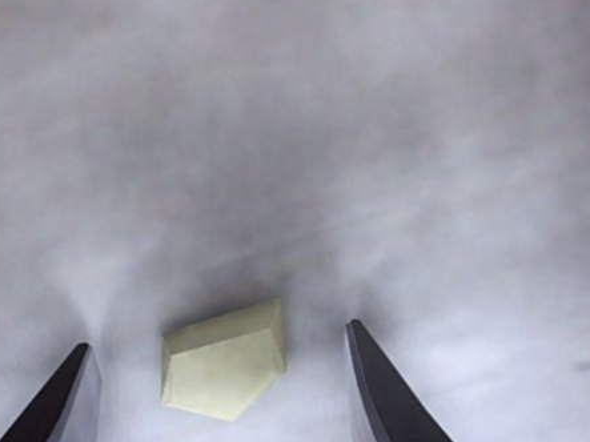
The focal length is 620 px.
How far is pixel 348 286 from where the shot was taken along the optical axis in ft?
0.363

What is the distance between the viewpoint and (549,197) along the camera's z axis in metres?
0.108

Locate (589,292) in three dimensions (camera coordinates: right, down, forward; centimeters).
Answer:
(5.3, 1.3, 11.4)

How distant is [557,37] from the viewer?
9.9 centimetres

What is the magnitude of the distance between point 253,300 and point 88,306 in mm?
29

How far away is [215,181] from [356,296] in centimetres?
3.3

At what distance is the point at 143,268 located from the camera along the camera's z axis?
107 millimetres

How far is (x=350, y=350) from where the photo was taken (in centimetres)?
10.1

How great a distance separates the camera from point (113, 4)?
0.305 ft

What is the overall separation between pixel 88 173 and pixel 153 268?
2.0cm

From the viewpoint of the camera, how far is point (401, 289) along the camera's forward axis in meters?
0.112

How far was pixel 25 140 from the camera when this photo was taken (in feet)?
0.323

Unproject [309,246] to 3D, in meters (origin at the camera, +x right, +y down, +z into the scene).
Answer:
(0.002, 0.004, 0.108)

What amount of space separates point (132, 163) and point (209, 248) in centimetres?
2.0

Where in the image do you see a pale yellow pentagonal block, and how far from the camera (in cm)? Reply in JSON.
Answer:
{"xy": [225, 357], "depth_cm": 10.8}
